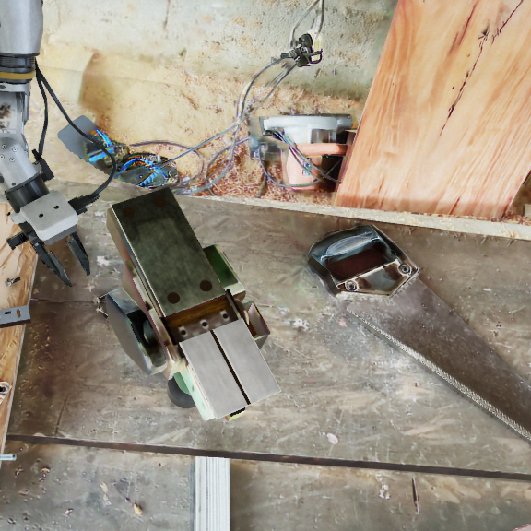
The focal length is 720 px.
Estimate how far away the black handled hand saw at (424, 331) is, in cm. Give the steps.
Physical size ≈ 37.4 cm
Edge pixels: (328, 231), (528, 439)
Size in the image = √((528 - 328)² + (439 - 231)²) = 289 px
Depth = focal length · physical size / size in the image = 720 · 37.4 / 289 = 93.2 cm
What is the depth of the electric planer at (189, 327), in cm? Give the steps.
Physical size ≈ 28.1 cm
Edge pixels: (116, 202), (241, 415)
Size in the image = √((241 - 116)² + (415 - 202)²) = 247 px
Depth = focal length · physical size / size in the image = 720 · 28.1 / 247 = 81.9 cm
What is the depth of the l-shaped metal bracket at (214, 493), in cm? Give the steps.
Physical size ≈ 4.1 cm
Edge pixels: (194, 493), (229, 493)
Size in the image = 229 - 194 = 35 px
Depth = focal length · physical size / size in the image = 720 · 4.1 / 35 = 84.3 cm
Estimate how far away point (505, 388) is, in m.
0.961
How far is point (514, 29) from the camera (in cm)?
171.3
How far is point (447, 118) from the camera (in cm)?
187.1
